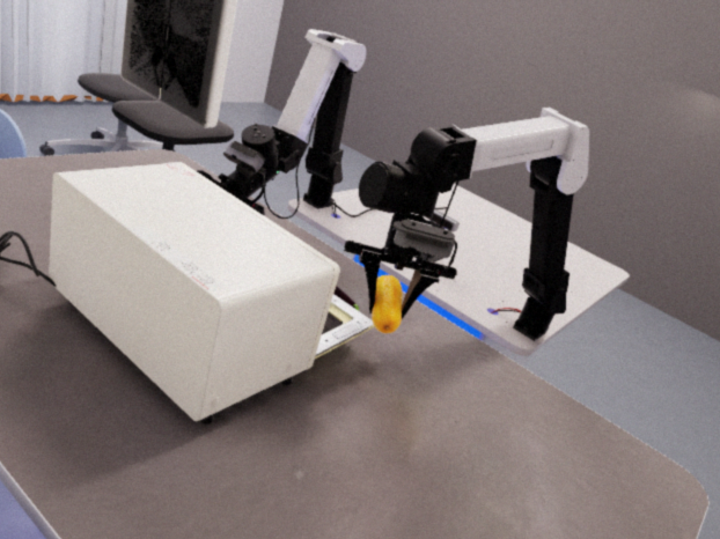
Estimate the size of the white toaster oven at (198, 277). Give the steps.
Actual size: about 40.9 cm
Edges: (86, 170), (298, 373)
Apparent size = sqrt((298 - 86)^2 + (373 - 170)^2) = 294 px
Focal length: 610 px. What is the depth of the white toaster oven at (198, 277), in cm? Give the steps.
Depth = focal length * actual size / apparent size = 610 * 40.9 / 294 = 84.9 cm
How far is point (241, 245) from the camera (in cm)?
79.6
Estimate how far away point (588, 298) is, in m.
1.481
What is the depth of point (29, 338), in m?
0.838
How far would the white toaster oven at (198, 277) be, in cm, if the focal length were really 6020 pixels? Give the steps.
Depth = focal length * actual size / apparent size = 6020 * 40.9 / 294 = 837.5 cm
